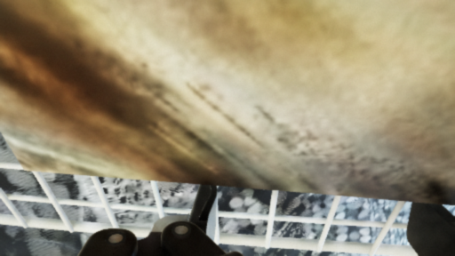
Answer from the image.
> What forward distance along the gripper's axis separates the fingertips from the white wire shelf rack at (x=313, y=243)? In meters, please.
Something like 0.018 meters.
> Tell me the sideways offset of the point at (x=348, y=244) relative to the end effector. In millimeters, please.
About 27 millimeters to the right, I think.
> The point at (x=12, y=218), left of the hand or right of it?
Left, judging by the image.
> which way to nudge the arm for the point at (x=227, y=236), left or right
Pretty sure it's left.
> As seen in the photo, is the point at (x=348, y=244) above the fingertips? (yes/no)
No.
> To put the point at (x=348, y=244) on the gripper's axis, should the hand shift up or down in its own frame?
It's down in the gripper's frame.
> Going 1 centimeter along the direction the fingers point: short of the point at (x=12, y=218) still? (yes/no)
Yes.
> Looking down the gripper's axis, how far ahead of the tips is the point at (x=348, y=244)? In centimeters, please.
1.8 centimeters along the approach axis.
